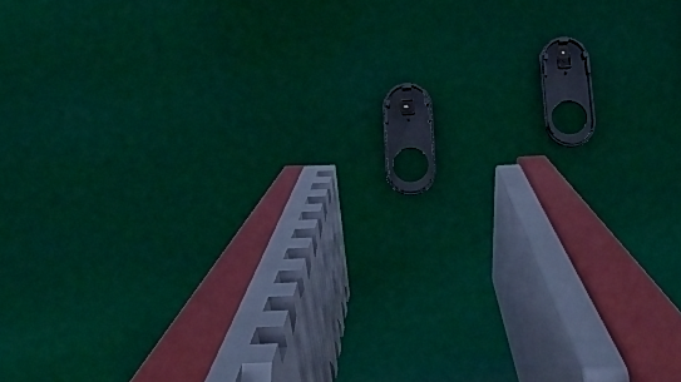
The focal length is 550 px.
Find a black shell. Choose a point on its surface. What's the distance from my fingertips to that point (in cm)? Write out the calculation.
Where the fingertips would meet: at (417, 227), depth ≈ 7.6 cm
Black shell: at (419, 137), depth ≈ 15.5 cm
Forward = object depth - fingertip depth = 15.5 - 7.6 = 7.9 cm
Right of the fingertips ≈ 0.0 cm
Down from the fingertips ≈ -2.7 cm
Straight-line distance = sqrt(forward^2 + right^2 + down^2) = sqrt(7.9^2 + 0.0^2 + (-2.7)^2) = 8.3 cm
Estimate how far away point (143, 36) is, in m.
0.16
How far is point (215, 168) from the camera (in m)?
0.16
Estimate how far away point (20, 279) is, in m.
0.15
